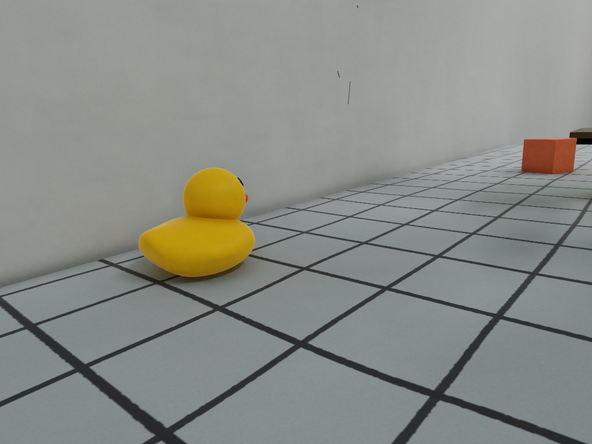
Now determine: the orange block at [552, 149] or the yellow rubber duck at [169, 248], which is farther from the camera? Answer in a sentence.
It would be the orange block.
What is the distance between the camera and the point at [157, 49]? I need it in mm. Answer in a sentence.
It's 218 millimetres away.
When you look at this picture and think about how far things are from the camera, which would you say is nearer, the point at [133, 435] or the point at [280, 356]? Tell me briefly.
The point at [133, 435], I think.
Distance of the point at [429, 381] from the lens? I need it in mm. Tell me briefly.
Around 100 millimetres.
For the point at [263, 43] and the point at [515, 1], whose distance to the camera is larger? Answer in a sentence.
The point at [515, 1], it's more distant.
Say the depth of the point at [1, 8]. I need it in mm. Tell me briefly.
Depth: 163 millimetres.
